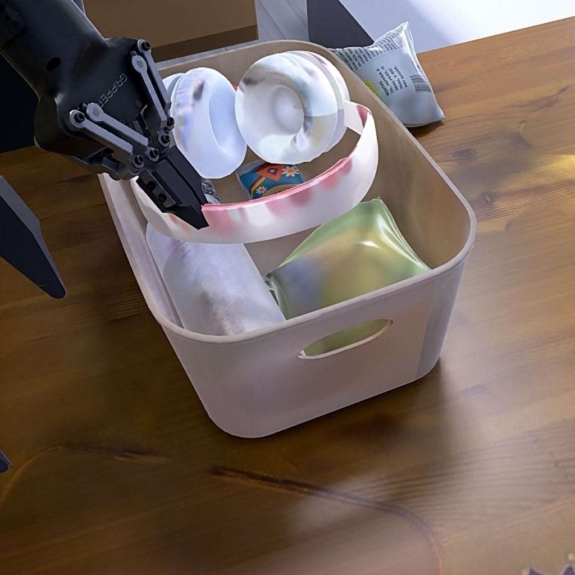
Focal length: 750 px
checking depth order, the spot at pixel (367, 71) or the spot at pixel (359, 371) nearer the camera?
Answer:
The spot at pixel (359, 371).
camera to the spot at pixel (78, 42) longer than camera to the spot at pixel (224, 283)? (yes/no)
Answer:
No.
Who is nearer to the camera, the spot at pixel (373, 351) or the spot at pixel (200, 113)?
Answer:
The spot at pixel (373, 351).
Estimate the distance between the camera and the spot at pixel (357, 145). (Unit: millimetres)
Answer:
492 mm.
